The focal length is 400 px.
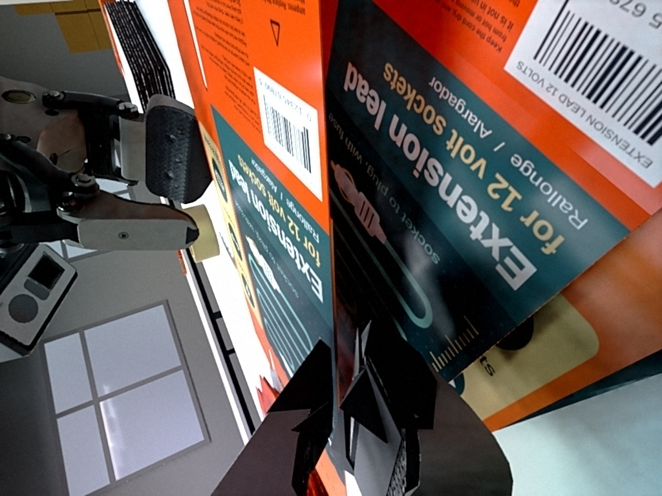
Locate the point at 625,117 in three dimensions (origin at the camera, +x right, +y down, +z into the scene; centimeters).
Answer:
(4.5, -2.0, 6.2)

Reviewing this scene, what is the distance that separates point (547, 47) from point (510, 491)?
79mm

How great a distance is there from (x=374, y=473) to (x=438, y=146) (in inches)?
3.18

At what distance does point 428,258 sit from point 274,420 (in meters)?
0.060

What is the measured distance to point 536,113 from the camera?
7.4 centimetres

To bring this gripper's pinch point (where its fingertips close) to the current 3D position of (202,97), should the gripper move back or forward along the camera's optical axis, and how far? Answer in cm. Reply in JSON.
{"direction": "forward", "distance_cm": 5.1}

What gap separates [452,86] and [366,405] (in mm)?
72

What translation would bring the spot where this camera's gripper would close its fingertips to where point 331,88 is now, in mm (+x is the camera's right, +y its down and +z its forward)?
(-1, -86, 17)

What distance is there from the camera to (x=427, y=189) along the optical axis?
107 mm

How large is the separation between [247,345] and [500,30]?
775 millimetres

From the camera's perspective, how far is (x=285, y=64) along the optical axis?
80 mm

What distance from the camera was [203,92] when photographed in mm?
163

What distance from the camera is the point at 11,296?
22.8 centimetres

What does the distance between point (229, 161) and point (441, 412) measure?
0.125 meters

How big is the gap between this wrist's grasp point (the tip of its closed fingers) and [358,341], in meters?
0.030

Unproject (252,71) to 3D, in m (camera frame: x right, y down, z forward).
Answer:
(-0.020, -0.044, 0.099)

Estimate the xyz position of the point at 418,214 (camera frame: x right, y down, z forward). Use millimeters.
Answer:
(25, -10, 113)

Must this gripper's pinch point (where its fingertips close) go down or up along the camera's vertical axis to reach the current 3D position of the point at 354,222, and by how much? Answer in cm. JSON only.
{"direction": "up", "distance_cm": 4.0}

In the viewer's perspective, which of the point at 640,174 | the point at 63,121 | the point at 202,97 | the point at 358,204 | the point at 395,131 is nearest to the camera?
the point at 640,174

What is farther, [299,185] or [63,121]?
[63,121]

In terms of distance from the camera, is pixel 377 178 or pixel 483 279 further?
pixel 377 178

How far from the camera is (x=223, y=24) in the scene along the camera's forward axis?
108mm

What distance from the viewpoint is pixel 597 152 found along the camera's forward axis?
6.7 centimetres

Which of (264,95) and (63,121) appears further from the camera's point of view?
(63,121)

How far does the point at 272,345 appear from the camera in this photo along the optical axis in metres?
0.240

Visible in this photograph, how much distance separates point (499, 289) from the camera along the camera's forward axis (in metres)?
0.095

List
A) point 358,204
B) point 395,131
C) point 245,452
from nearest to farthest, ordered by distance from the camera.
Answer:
1. point 245,452
2. point 395,131
3. point 358,204
